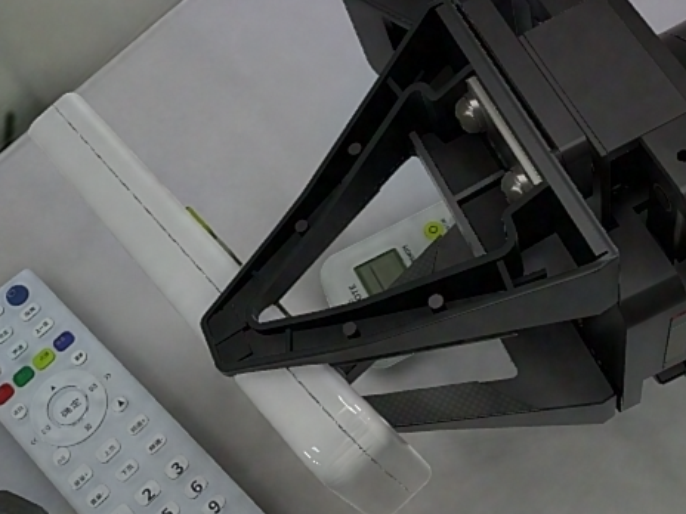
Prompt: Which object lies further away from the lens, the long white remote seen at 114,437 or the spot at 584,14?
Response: The long white remote seen at 114,437.

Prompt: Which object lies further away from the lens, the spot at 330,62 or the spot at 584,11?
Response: The spot at 330,62.

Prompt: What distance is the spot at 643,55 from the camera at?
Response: About 15.8 centimetres.

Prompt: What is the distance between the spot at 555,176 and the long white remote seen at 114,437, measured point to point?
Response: About 23.3 centimetres.

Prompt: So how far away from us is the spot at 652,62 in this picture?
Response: About 15.7 centimetres.

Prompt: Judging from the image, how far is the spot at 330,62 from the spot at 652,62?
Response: About 28.4 centimetres.

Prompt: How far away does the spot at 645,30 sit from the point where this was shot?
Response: About 16.0 centimetres.

